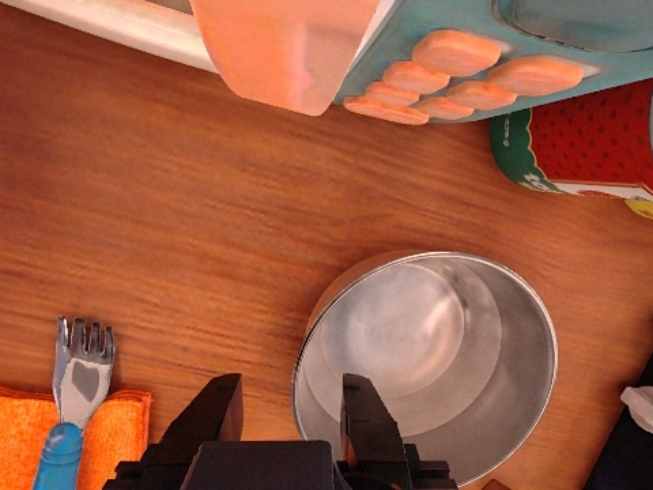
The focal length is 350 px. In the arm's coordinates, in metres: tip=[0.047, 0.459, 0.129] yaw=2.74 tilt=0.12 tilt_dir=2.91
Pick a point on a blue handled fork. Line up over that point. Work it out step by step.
Blue handled fork: pixel (80, 398)
Going straight down, the gripper lands at: (289, 339)
Gap right in the image ≈ -0.103 m
Gap up in the image ≈ -0.020 m
Image right, in the arm's axes = (cos(yaw), sin(yaw)) = (cos(2.74), sin(2.74)) = (-0.920, 0.391)
Image up, in the arm's axes = (-sin(yaw), cos(yaw)) = (-0.391, -0.920)
Move = gap right · image right + gap up · image up = -0.103 · (-0.920, 0.391) + (-0.020) · (-0.391, -0.920) = (0.103, -0.022) m
New position = tip + move = (0.047, 0.459) + (0.103, -0.022) = (0.150, 0.437) m
Length of the move = √(0.103² + (-0.022)²) = 0.105 m
Already lined up (within 0.02 m)? 0.105 ≥ 0.02, so no
